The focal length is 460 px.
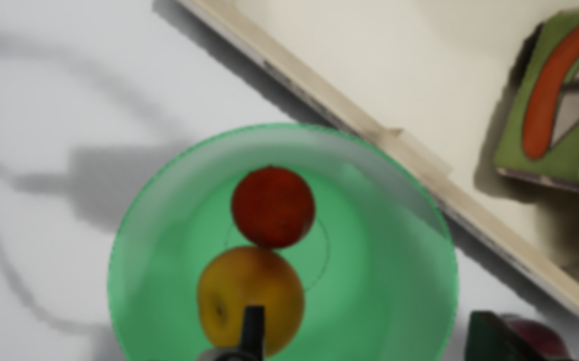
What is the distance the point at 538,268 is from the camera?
229 mm

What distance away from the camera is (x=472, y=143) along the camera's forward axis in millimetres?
269

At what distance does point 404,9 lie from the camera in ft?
0.849

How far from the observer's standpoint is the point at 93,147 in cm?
26.4

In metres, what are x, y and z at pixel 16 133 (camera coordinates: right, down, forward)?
(-0.160, -0.027, 0.261)

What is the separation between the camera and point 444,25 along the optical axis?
0.856 ft

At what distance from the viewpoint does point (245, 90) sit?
0.868 ft

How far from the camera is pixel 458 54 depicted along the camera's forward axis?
0.263 metres

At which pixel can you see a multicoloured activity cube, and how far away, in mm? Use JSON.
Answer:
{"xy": [569, 99], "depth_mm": 216}

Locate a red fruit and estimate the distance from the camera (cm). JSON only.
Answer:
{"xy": [285, 206], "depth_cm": 22.5}

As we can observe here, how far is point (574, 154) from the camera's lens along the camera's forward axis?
20.2cm

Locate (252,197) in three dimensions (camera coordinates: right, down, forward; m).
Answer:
(-0.020, 0.010, 0.230)
